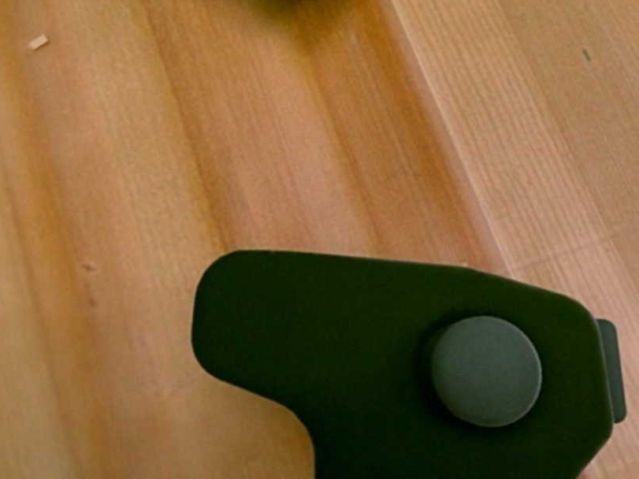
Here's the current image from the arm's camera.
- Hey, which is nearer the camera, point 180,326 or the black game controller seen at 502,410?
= black game controller seen at 502,410
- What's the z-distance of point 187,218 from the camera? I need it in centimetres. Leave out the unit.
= 20.8
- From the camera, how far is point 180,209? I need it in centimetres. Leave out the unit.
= 20.9
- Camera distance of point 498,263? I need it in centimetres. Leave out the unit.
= 21.1
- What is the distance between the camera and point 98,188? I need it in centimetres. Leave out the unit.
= 20.9
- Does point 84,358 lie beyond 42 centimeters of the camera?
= No
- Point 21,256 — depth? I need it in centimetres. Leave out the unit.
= 20.1
